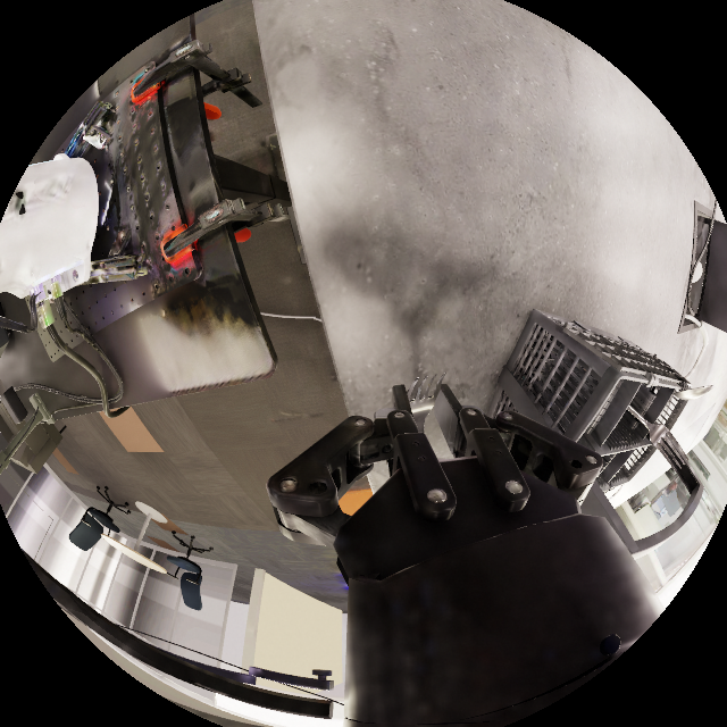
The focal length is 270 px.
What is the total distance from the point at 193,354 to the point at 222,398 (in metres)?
1.34

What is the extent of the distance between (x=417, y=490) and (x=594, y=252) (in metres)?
0.28

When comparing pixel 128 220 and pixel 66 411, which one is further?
pixel 66 411

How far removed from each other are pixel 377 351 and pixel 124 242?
304 millimetres

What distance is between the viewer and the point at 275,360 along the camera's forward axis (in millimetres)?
311

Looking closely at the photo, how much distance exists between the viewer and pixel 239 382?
12.58 inches

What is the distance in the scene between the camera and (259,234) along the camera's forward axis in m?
1.01

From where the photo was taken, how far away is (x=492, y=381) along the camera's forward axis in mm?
253

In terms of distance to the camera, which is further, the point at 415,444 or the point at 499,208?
the point at 499,208

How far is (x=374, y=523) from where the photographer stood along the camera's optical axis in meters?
0.07

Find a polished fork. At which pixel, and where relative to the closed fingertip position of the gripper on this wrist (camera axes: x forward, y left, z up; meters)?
(656, 437), offset (-0.017, -0.274, -0.056)

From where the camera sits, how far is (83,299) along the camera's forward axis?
0.23m

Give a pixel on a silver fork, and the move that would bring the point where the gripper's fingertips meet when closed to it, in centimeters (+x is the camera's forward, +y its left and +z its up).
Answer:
(417, 406), offset (0.1, 0.1, -0.5)

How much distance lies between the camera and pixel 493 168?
15.2 centimetres

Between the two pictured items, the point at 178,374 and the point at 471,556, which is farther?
the point at 178,374

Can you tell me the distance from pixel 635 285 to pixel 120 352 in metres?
0.70

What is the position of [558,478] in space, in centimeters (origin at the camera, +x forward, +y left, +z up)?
(8.0, -7.7, -4.5)

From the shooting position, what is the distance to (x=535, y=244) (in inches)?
7.18

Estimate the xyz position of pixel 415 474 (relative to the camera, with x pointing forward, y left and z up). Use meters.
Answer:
(0.078, -0.016, -0.035)
